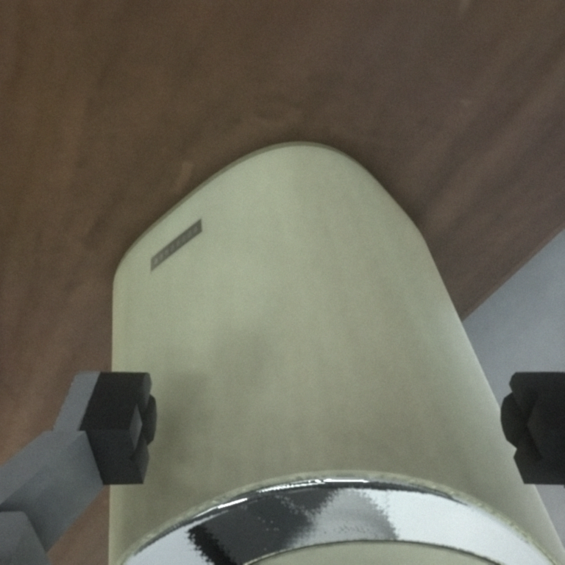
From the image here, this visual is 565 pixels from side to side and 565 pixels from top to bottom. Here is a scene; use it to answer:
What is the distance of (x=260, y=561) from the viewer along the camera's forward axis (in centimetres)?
14.1

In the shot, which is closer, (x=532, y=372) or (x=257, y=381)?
(x=532, y=372)

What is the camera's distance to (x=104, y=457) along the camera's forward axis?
107mm

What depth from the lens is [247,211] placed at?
0.19m

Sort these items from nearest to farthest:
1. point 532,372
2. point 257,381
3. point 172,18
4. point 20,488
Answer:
point 20,488 → point 532,372 → point 257,381 → point 172,18

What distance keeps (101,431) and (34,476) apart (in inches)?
0.53

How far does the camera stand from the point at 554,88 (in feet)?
0.68

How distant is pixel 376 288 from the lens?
0.16 metres

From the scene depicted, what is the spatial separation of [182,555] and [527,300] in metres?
0.31

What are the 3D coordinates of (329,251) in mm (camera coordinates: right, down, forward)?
(15, -10, 167)

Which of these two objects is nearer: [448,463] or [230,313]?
[448,463]

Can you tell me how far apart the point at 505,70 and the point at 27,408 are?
28.7cm

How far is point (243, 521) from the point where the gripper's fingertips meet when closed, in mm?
39

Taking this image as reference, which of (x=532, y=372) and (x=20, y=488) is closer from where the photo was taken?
(x=20, y=488)

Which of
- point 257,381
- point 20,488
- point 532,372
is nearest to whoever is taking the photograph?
point 20,488

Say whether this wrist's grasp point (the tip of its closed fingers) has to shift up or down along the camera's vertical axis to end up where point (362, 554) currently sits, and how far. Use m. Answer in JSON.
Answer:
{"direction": "down", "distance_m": 0.045}

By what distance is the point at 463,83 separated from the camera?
20.1 cm

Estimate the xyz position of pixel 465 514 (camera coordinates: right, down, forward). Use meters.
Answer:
(0.042, 0.054, 0.126)

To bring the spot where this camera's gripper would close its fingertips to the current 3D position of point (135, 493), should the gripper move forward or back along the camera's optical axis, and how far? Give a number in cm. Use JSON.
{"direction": "forward", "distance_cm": 2.5}

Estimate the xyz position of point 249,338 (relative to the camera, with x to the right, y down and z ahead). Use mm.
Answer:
(-9, 15, 151)

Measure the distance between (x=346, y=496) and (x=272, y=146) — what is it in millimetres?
131

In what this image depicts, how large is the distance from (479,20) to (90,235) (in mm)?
166

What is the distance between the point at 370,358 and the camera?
5.57 inches

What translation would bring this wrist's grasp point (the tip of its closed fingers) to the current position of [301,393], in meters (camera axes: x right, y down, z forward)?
(-0.006, 0.004, 0.012)

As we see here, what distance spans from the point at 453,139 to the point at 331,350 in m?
0.12

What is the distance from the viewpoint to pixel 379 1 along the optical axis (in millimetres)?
175

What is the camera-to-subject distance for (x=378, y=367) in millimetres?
140
